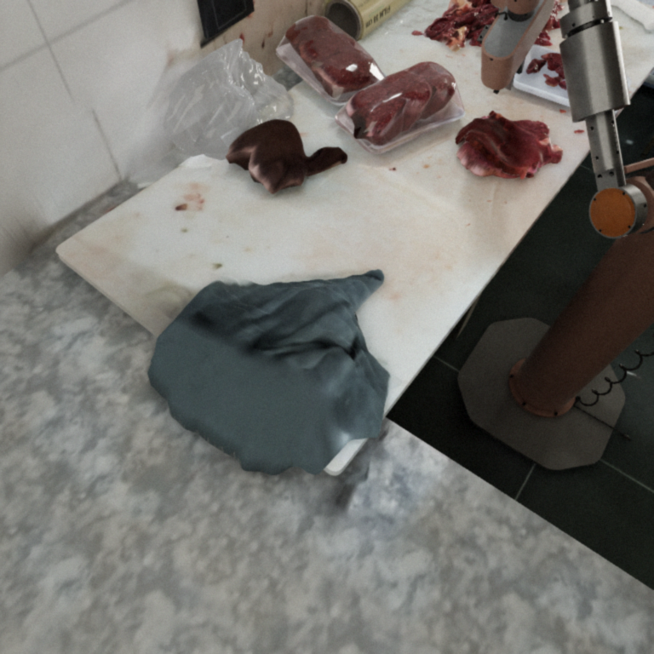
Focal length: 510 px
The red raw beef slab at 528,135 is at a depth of 0.876m.
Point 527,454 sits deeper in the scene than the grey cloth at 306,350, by 0.905m.
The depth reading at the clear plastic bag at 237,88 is 0.790m.
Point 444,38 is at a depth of 1.048m.
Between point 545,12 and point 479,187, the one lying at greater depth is point 479,187.
